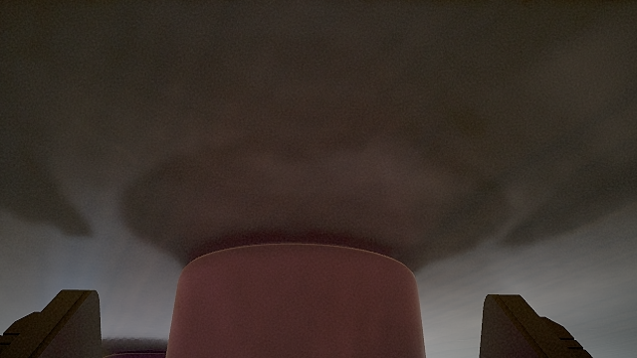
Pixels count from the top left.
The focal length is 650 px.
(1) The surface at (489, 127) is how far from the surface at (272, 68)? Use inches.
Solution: Straight line: 1.3 in.
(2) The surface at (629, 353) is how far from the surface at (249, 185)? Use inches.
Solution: Straight line: 9.3 in.
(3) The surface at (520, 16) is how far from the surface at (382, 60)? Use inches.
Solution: Straight line: 0.6 in.
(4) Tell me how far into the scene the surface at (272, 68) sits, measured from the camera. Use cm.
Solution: 7.8 cm.
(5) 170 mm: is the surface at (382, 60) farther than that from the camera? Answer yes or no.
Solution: no
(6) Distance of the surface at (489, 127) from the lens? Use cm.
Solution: It's about 9.2 cm away.
